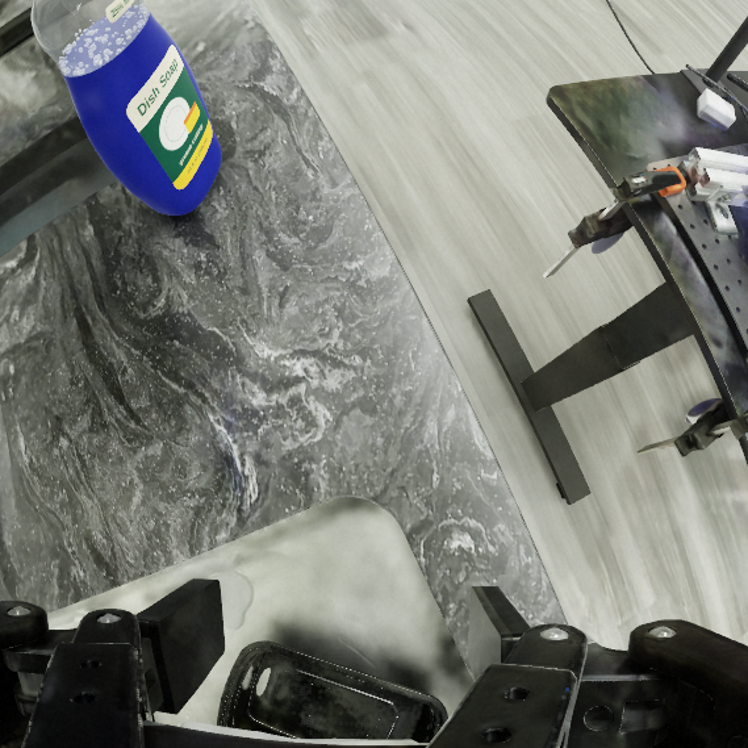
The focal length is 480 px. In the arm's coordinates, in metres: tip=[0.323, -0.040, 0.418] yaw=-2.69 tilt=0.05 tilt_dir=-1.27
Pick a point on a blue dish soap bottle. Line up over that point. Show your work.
Blue dish soap bottle: at (88, 7)
Going straight down, the gripper lands at: (370, 515)
Gap right in the image: about -0.150 m
Gap up in the image: about 0.275 m
Image right, in the arm's axes = (cos(yaw), sin(yaw)) = (cos(-2.69), sin(-2.69)) = (-0.900, -0.436)
Image up, in the arm's axes = (-sin(yaw), cos(yaw)) = (0.436, -0.900)
Move = gap right * image right + gap up * image up = -0.150 * (-0.900, -0.436) + 0.275 * (0.436, -0.900) = (0.255, -0.182) m
New position = tip + move = (0.323, -0.040) + (0.255, -0.182) = (0.578, -0.222) m
Length of the move = sqrt(0.255^2 + (-0.182)^2) = 0.313 m
Lined up to begin with (within 0.02 m)? 0.313 >= 0.02, so no
